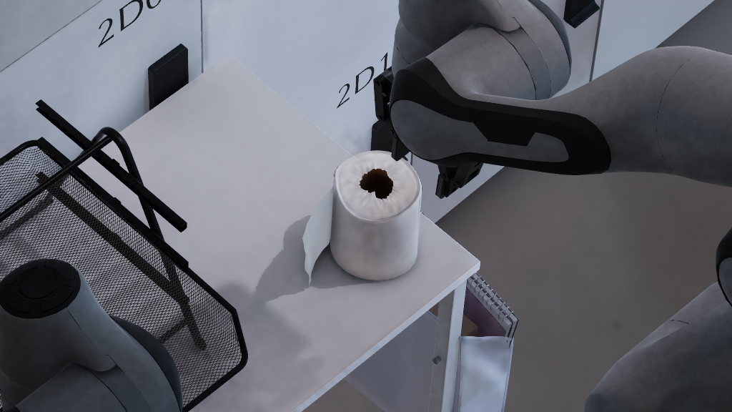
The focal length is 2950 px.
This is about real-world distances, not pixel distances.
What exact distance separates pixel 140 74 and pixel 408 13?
646 millimetres

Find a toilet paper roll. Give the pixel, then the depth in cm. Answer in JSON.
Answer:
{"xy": [364, 203], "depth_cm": 312.3}

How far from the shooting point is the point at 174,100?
3.333m

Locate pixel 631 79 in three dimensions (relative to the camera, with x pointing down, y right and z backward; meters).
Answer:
(-0.108, 0.225, -2.504)

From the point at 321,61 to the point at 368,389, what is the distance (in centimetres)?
40.3

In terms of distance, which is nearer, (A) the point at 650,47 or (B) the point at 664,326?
(B) the point at 664,326

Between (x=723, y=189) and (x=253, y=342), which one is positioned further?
(x=723, y=189)

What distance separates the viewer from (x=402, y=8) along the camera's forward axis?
8.940 ft

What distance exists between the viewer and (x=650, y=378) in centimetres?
265.3

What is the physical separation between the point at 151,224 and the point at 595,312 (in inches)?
47.42

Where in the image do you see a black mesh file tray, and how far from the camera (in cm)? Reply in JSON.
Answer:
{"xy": [240, 340], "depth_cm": 298.8}

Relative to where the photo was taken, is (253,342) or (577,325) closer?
(253,342)

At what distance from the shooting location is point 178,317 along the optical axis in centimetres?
315.6

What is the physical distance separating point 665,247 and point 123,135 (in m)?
1.127

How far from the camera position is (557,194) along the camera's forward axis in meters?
4.226

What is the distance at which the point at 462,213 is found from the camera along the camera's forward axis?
4200mm

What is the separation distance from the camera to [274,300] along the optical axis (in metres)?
3.174

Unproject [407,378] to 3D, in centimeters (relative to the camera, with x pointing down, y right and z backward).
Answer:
(20.3, 4.9, -348.8)

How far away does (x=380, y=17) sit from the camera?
3645 millimetres

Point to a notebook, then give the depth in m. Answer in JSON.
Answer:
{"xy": [490, 294], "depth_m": 3.436}
